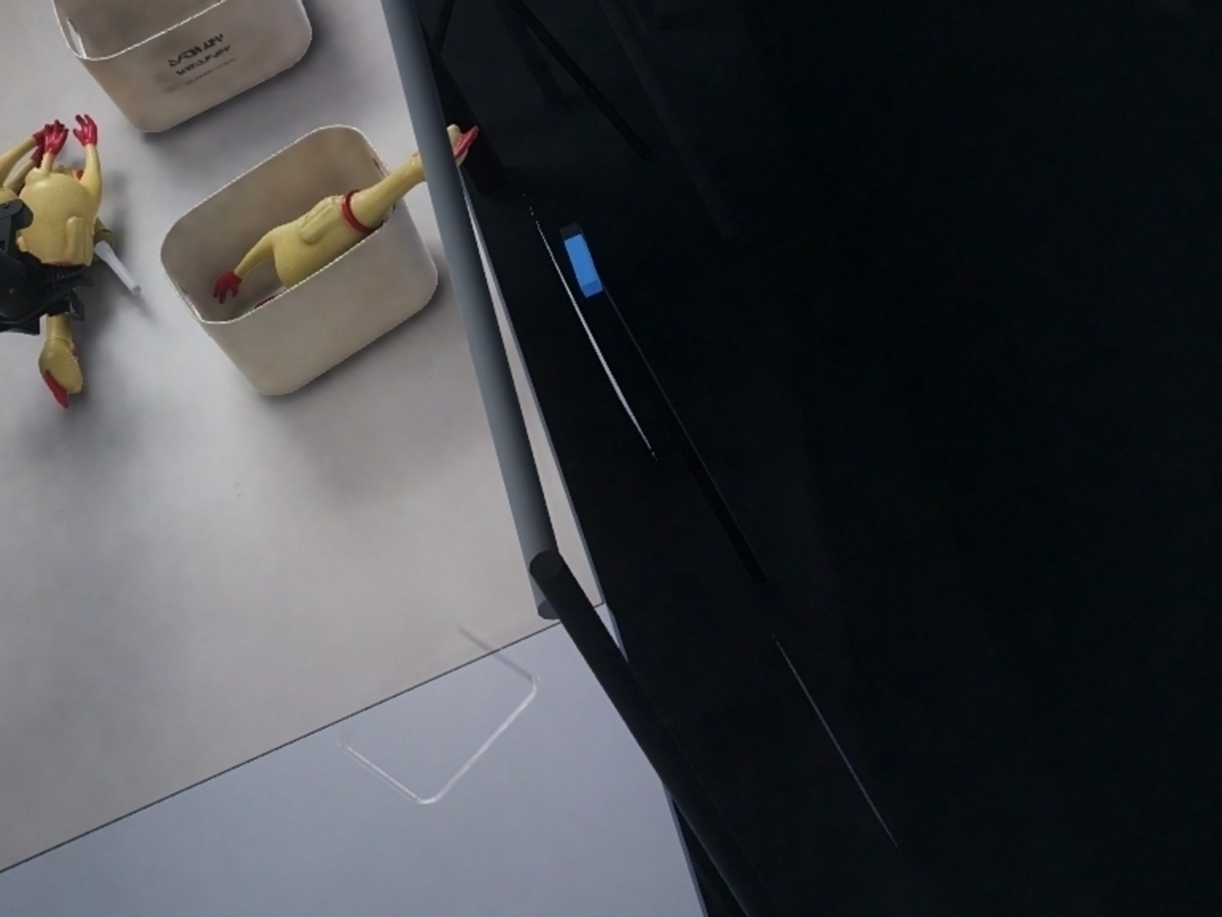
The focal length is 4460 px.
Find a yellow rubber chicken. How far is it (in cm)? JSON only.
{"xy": [72, 222], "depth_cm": 472.9}
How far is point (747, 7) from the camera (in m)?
5.72
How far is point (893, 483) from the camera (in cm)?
518.0
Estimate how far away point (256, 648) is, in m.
4.39
